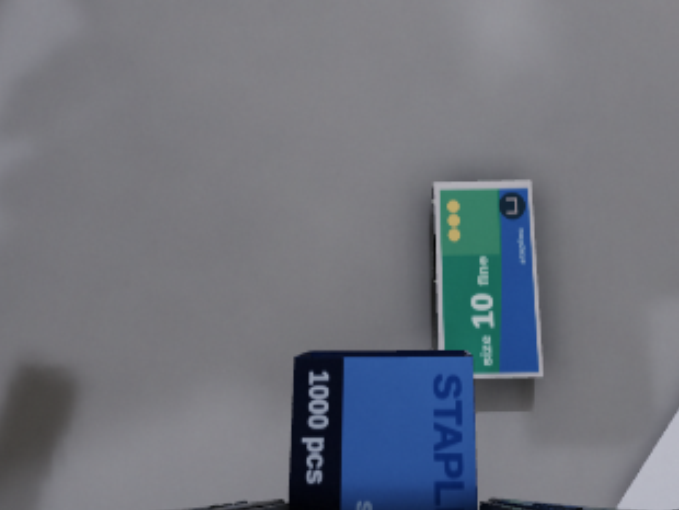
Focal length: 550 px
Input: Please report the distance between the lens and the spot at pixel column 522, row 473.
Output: The spot at pixel column 522, row 473 sits about 0.157 metres away.
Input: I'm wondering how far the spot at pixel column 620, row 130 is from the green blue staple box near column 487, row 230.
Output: approx 0.056 metres
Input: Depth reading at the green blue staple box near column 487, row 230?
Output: Close to 0.148 metres.
